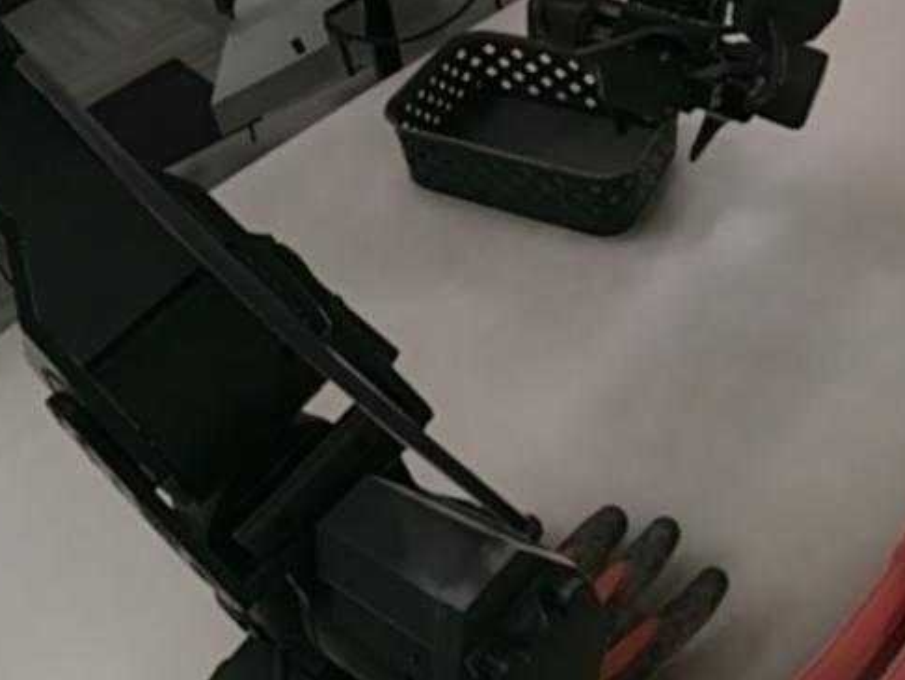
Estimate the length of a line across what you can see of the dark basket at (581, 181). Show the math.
Real size ≈ 20.6 cm
Edges: (396, 89), (668, 167)
Apparent size = √((668 - 396)² + (167 - 89)²) = 283 px
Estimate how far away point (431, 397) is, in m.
0.564
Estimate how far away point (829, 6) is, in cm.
42.9
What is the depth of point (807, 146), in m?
0.658
